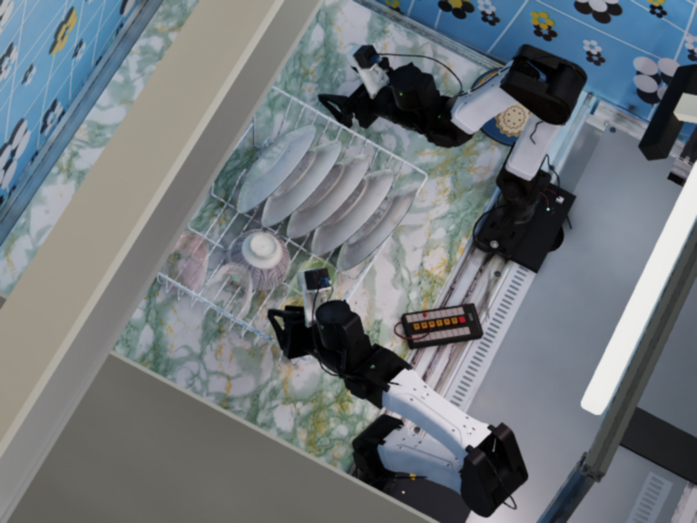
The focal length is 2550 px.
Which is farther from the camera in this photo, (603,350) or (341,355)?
(603,350)

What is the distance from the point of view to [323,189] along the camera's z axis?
14.423 ft

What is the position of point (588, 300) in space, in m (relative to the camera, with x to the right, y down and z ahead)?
(0.426, 0.069, 4.537)

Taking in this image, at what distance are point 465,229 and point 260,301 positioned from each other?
411 millimetres

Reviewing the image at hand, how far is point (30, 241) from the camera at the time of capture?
436.8 cm

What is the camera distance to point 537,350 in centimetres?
446.6

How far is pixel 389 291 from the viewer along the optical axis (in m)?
4.466

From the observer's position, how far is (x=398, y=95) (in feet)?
14.446

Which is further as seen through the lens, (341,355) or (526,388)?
(526,388)

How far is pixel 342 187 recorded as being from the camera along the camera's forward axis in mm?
4349

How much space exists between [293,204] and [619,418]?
3.759 feet

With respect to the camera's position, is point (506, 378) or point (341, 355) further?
point (506, 378)

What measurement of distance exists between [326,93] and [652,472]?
2.972 ft

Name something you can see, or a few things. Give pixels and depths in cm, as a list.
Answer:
- black box (457,319): 444.1 cm
- white plate (281,156): 437.0 cm

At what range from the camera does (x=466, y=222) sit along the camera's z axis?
4.566m

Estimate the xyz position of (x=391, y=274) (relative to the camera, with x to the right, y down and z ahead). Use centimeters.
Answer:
(7.6, 2.3, 448.2)

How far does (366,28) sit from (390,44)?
0.054 m

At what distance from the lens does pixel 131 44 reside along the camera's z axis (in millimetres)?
4628
